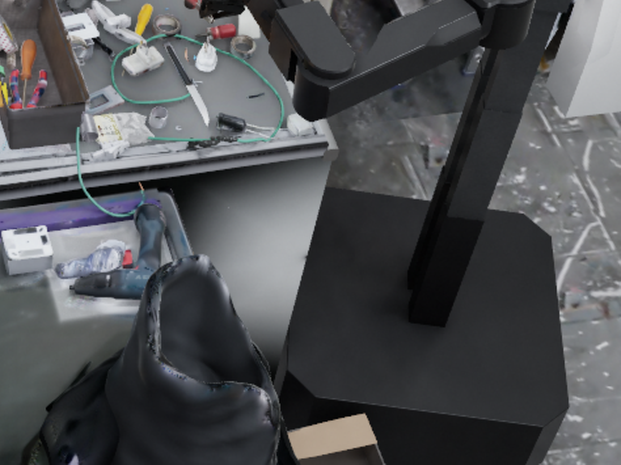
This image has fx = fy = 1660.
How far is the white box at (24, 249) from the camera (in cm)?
274.4
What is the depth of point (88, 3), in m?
3.22
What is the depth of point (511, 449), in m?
3.54
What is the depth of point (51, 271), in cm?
281.5
